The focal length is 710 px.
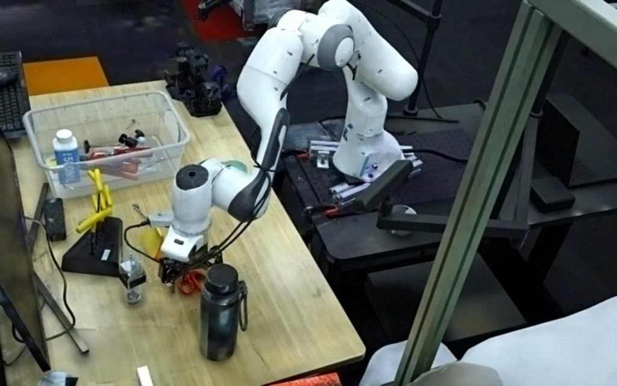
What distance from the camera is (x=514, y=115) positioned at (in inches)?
42.50

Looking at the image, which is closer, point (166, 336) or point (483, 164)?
point (483, 164)

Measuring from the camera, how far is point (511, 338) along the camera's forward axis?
5.124ft

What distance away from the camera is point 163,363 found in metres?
1.534

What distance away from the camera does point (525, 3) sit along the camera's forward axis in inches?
39.05

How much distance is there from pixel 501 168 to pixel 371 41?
69.3cm

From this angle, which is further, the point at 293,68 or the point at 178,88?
the point at 178,88

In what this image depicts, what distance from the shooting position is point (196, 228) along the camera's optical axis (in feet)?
5.021

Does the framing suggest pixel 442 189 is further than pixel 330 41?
Yes

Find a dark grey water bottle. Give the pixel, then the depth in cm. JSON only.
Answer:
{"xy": [217, 343], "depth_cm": 151.0}

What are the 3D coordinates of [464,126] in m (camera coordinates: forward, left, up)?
(2.453, -0.538, 0.229)

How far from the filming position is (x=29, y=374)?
147.5 cm

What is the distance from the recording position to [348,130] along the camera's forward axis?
6.623 feet

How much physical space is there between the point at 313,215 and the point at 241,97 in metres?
0.578

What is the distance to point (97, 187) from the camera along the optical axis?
1598 mm

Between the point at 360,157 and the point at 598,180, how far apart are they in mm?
821

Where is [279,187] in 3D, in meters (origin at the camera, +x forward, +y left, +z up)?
(2.254, 0.091, 0.016)

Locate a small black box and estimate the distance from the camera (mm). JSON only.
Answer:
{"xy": [551, 196], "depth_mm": 2149}

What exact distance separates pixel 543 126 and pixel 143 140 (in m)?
1.239
